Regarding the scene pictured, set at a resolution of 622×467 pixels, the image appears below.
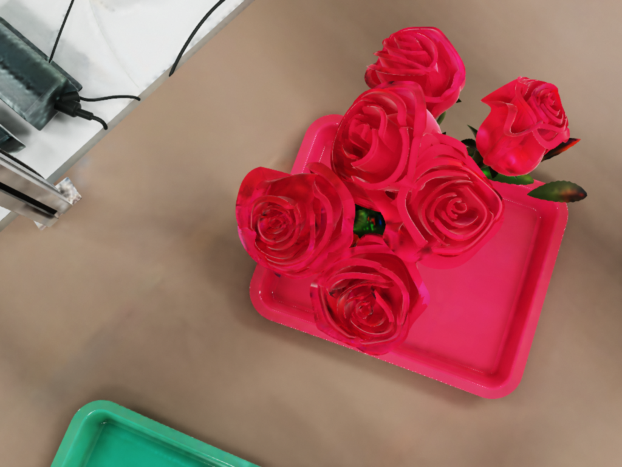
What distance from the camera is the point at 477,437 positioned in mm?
740

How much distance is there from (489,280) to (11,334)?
58.6 cm

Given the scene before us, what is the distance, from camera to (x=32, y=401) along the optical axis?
0.76 m

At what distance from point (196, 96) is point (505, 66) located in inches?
15.86

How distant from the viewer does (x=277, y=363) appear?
758 mm

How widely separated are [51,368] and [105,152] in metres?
0.27

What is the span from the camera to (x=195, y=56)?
828mm

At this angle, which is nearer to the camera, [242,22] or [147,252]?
[147,252]

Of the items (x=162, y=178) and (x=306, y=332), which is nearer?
(x=306, y=332)

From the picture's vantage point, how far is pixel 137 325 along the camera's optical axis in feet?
2.52

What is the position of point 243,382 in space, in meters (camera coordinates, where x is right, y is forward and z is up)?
(-0.081, 0.755, -0.178)

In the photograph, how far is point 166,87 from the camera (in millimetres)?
821

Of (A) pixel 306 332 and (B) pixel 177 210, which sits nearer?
(A) pixel 306 332

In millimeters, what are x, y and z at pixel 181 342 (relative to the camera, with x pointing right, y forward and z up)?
(-156, 764, -131)

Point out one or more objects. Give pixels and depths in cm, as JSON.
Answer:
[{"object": "power supply", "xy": [34, 98], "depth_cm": 77.5}]

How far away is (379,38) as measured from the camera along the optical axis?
829 mm

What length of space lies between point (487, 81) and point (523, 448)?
1.491 feet

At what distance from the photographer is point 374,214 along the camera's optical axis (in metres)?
0.53
